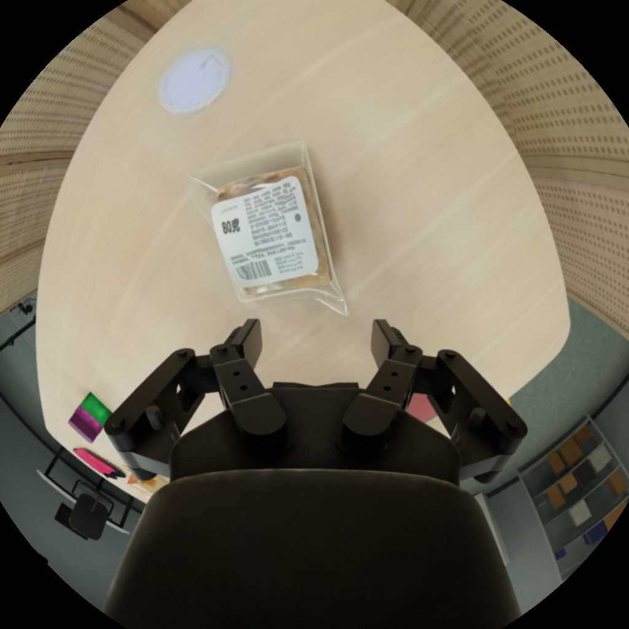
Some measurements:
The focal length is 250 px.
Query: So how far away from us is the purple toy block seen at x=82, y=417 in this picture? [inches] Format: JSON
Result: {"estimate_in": 11.4}
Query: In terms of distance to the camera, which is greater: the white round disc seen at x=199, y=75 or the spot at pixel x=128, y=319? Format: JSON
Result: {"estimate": "spot at pixel x=128, y=319"}
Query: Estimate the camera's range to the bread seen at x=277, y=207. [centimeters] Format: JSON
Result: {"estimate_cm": 15.7}
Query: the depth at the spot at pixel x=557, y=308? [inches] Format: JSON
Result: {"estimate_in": 9.6}
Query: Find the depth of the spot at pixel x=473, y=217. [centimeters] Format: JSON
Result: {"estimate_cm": 20.0}
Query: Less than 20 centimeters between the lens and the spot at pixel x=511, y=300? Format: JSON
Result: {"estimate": false}
